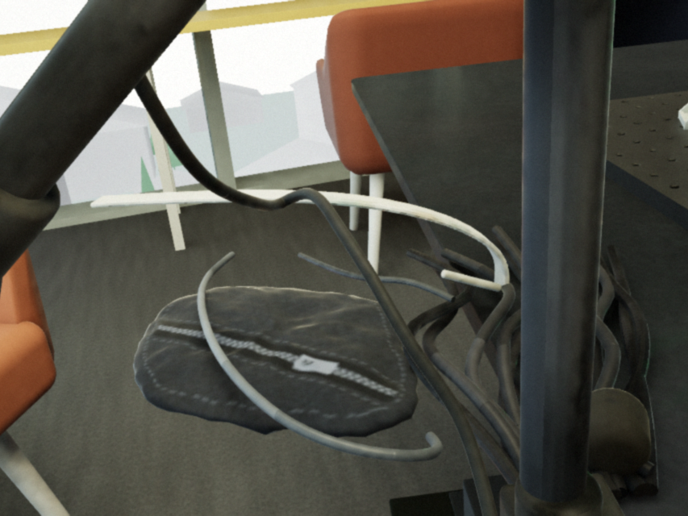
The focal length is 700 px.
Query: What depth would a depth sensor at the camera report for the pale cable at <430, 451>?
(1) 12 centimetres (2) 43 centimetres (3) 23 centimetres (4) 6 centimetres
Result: 3
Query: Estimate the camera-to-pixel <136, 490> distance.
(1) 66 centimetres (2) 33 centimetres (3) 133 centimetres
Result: 3
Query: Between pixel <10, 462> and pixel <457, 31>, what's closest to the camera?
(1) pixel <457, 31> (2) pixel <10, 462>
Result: 2
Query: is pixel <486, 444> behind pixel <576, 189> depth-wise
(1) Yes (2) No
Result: 1
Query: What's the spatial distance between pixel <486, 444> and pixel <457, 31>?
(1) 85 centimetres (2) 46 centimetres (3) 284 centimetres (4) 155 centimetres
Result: 4
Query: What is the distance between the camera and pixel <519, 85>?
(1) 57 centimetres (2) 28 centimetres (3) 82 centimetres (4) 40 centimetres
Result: 3
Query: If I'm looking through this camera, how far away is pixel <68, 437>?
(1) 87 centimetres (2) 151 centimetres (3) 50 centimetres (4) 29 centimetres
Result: 2
